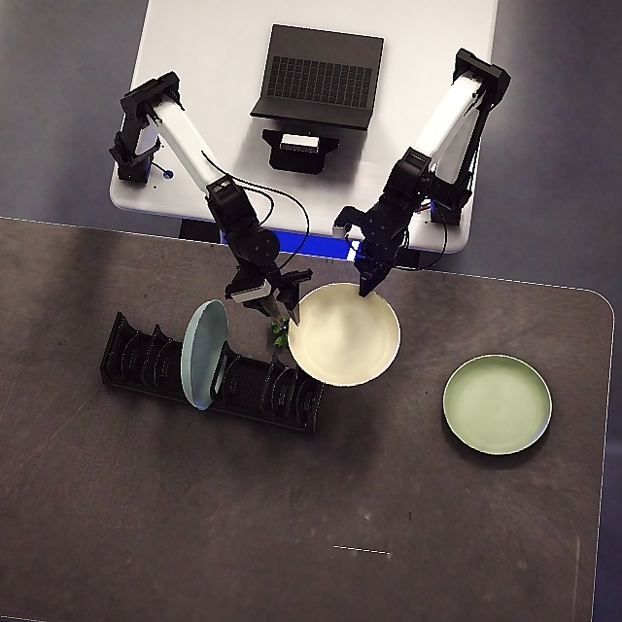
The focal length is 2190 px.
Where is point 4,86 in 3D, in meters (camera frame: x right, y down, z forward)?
(-0.718, -0.524, 5.128)

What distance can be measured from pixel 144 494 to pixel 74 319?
0.371m

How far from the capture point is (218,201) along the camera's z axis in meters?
3.668

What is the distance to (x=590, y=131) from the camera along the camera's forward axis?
509.7cm

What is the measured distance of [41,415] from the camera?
3943 mm

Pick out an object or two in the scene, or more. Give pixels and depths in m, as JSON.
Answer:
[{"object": "green plate", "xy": [493, 395], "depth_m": 3.969}, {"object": "laptop", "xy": [334, 78], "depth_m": 4.249}, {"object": "beige plate", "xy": [352, 352], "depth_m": 3.815}, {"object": "black plate rack", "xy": [295, 389], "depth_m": 3.965}]

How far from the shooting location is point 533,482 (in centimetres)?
389.9

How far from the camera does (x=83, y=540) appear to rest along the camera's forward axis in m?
3.838

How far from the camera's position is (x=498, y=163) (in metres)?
5.056

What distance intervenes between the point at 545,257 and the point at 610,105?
437 mm

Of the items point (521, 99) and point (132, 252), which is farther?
point (521, 99)

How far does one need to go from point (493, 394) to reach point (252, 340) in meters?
0.451

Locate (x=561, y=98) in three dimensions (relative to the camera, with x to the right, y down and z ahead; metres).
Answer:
(0.587, -0.498, 5.136)

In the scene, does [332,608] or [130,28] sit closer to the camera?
[332,608]

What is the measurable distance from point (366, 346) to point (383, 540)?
0.344 metres

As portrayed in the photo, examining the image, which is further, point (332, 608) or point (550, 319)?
point (550, 319)

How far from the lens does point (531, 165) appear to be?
505.5 cm

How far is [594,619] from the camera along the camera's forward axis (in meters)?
4.572
